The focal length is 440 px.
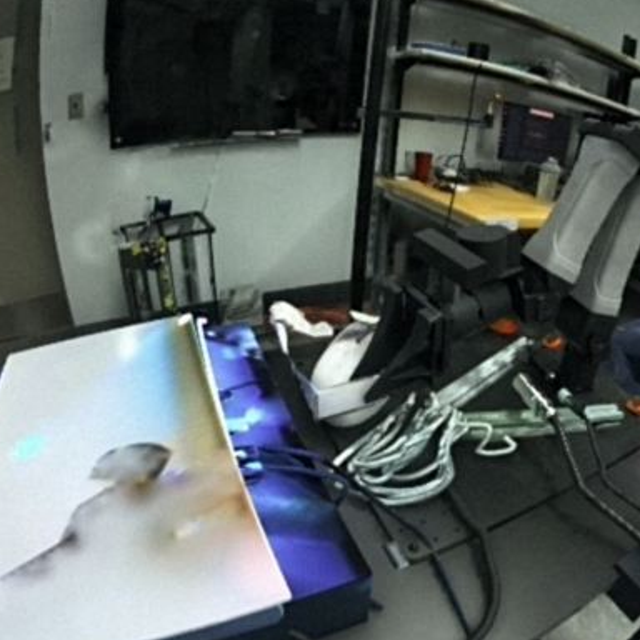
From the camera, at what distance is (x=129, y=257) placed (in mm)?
1623

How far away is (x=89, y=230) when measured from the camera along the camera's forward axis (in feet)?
6.315

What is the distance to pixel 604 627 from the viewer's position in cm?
82.0

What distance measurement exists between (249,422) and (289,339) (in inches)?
71.25

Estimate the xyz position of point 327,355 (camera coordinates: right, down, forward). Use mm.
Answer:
(9, 44, 551)

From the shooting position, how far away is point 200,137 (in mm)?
1896

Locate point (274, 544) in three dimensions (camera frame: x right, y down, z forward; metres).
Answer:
(-0.041, 0.171, 0.312)

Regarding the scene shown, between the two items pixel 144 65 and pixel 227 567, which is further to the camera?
pixel 144 65

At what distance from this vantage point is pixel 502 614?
319 millimetres

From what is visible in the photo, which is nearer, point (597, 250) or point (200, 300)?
point (597, 250)

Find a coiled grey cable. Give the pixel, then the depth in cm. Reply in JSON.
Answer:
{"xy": [415, 445], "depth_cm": 48.0}

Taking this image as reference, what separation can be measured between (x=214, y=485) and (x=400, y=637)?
0.211 meters

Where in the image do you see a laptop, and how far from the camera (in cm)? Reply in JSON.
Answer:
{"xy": [95, 520], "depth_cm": 27.4}

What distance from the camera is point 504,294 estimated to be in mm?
489

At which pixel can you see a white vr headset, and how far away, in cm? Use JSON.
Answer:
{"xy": [325, 385], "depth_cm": 51.5}

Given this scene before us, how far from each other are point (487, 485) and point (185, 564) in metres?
0.348

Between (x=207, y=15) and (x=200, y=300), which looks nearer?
(x=207, y=15)

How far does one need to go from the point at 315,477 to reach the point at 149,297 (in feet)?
6.644

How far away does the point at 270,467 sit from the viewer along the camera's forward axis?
1.192ft

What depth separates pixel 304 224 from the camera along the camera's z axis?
2.296 m
